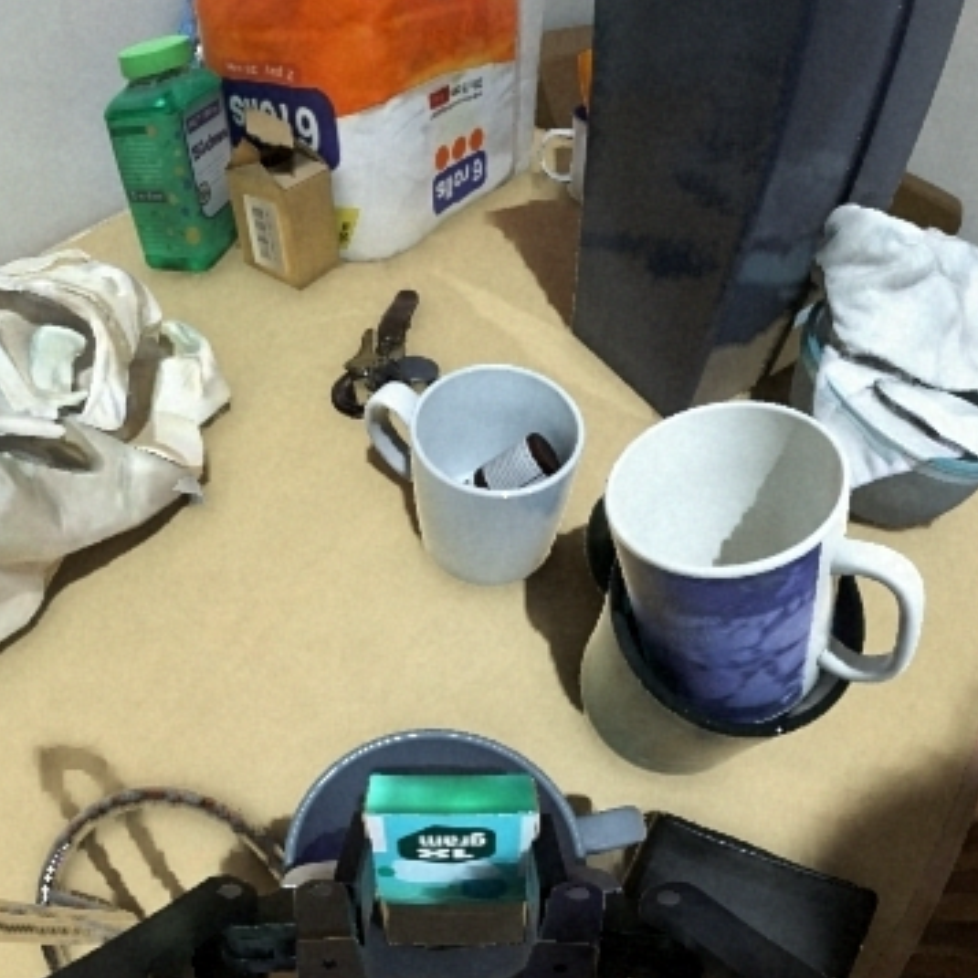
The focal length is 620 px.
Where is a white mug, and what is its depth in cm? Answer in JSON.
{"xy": [494, 535], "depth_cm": 26.2}
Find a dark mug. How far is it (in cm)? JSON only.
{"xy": [667, 738], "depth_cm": 19.4}
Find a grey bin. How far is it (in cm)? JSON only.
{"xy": [804, 119], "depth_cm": 22.5}
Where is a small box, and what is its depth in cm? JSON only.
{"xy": [483, 836], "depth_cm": 12.9}
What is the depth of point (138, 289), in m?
0.34
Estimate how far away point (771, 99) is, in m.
0.22
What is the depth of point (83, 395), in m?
0.28
